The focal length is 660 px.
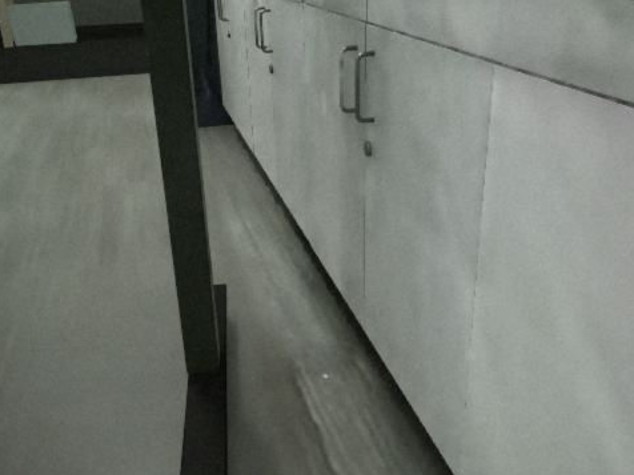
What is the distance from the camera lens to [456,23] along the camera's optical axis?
735mm

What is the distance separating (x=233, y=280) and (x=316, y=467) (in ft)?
2.28

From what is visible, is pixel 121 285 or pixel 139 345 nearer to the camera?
pixel 139 345

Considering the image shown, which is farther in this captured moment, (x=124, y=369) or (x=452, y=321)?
(x=124, y=369)

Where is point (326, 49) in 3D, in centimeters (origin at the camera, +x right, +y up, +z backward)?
(1.9, 35.3, -124.0)

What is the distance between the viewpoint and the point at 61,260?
1.82 metres

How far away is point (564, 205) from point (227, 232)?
1465 millimetres

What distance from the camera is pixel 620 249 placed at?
1.687ft

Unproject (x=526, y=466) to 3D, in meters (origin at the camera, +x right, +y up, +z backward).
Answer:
(0.222, -0.243, -0.701)

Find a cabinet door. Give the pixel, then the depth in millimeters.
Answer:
(342, 131), 1207 millimeters

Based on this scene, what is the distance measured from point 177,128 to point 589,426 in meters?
0.70

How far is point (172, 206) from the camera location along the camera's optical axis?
3.441 ft

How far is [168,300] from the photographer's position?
1595 mm

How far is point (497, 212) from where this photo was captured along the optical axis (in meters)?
0.69

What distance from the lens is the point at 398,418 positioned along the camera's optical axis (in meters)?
1.18

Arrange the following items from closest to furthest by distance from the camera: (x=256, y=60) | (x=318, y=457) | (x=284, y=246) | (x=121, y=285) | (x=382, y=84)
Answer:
(x=382, y=84), (x=318, y=457), (x=121, y=285), (x=284, y=246), (x=256, y=60)

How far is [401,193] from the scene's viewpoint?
96.0cm

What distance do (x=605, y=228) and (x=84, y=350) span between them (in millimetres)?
1164
